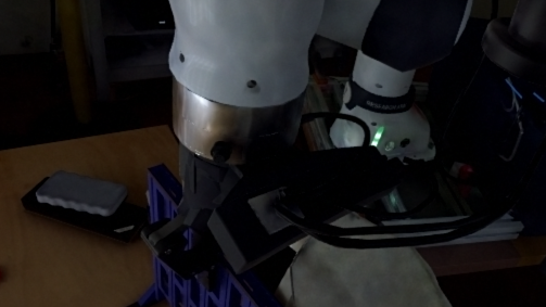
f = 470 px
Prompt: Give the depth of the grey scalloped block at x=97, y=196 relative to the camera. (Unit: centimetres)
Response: 75

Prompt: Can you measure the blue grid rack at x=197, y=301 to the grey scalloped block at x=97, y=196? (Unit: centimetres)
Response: 26

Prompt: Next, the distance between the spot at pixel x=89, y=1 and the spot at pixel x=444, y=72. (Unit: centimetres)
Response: 138

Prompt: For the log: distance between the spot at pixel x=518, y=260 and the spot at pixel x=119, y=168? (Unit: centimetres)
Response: 73

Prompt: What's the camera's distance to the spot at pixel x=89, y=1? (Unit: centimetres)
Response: 191

